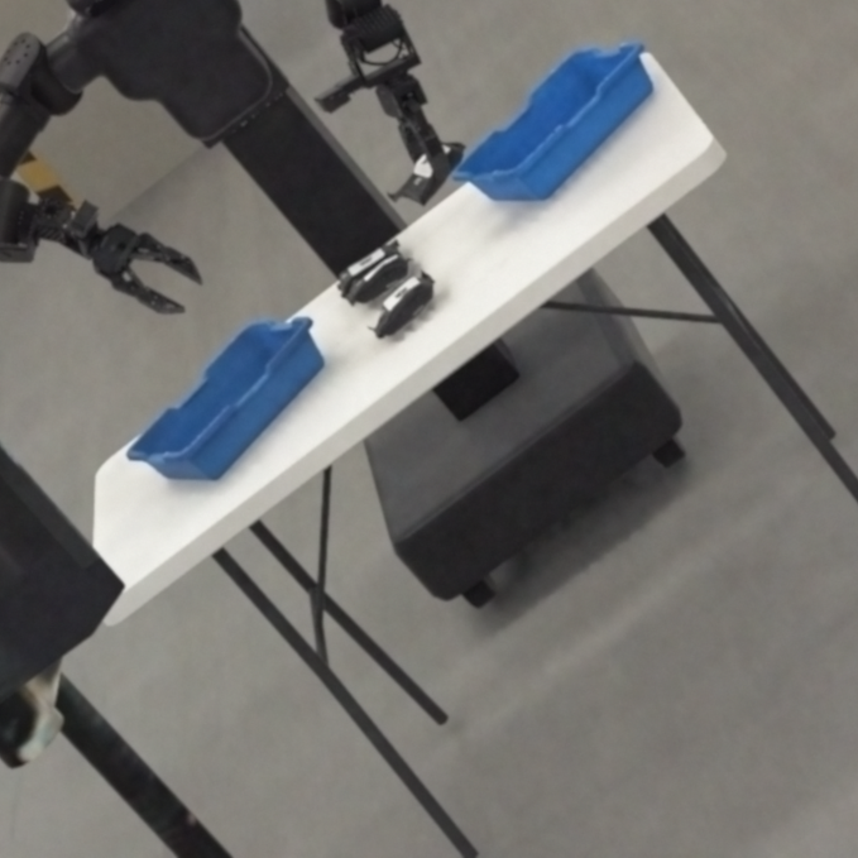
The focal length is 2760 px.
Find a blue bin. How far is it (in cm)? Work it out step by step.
Position in the image: (250, 393)
Endpoints: (161, 476), (312, 318)
Span in the image = √((312 − 161)² + (476 − 318)²) = 219 px
Physical span ≈ 35.1 cm
Distance from the camera = focal length × physical span / span in the image = 2760 × 35.1 / 219 = 442.4 cm
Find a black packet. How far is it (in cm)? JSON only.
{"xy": [422, 193], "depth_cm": 432.8}
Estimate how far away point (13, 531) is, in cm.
277.9
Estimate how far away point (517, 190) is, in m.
4.348
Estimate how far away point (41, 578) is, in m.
2.790
